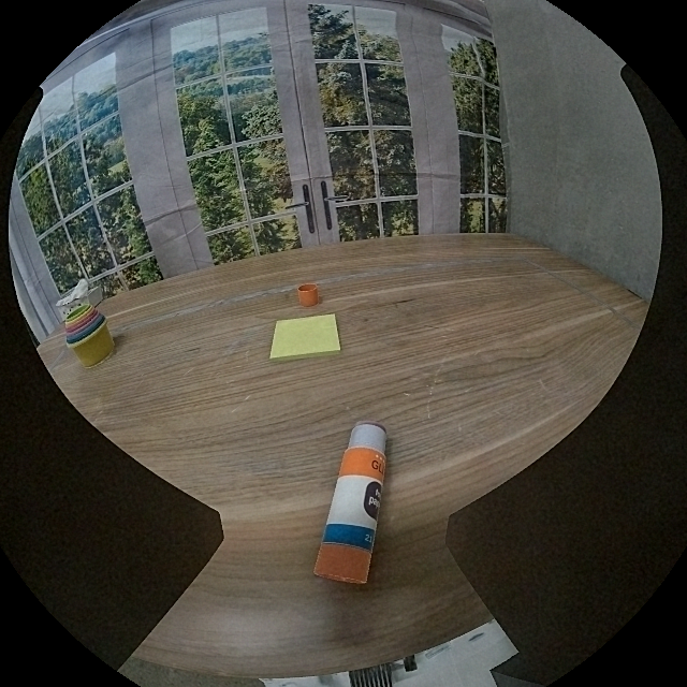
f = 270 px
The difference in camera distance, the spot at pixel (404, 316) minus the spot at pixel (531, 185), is -0.275 m.
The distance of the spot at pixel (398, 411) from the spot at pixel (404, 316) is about 0.158 m.
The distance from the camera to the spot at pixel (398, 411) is 0.216 m.
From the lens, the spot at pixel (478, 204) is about 0.736 m away.
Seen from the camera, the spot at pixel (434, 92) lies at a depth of 0.502 m.
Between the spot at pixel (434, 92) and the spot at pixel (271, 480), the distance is 0.903 m.
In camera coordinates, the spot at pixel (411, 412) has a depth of 0.213 m.
